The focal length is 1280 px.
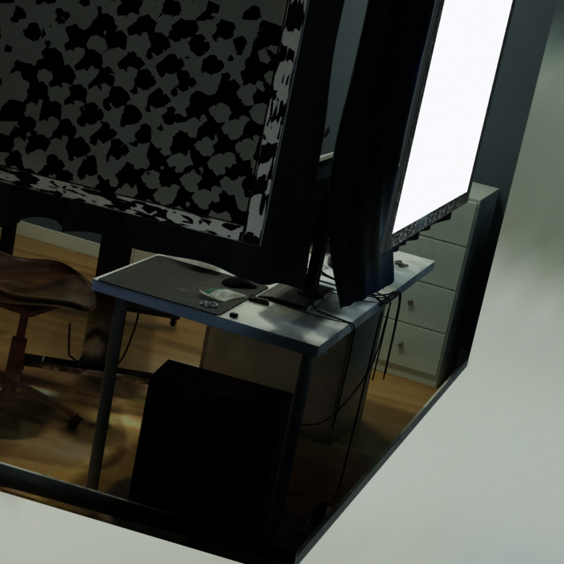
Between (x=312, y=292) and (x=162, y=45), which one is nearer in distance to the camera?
(x=162, y=45)

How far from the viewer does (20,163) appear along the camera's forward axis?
3.81 meters

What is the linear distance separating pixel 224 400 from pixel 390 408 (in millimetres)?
1650

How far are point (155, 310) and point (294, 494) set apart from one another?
1669 millimetres

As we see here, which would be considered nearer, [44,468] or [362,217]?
[362,217]

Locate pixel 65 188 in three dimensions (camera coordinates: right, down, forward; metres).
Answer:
(-0.644, -0.278, 3.814)

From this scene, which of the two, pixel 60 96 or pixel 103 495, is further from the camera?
pixel 103 495

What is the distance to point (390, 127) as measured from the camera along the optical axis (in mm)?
4064

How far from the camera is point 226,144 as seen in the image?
3649 millimetres

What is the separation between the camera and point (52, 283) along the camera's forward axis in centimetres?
463.7

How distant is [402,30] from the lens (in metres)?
3.83

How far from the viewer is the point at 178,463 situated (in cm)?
408.5

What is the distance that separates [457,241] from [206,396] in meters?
2.06

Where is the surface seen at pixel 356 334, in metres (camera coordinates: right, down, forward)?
(0.283, 0.199, 4.898)

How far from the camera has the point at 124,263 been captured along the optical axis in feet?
19.18

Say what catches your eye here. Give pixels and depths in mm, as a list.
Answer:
- brown chair (27,289): 4535 mm

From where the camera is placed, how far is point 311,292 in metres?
4.15

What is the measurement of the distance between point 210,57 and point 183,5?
0.16 meters
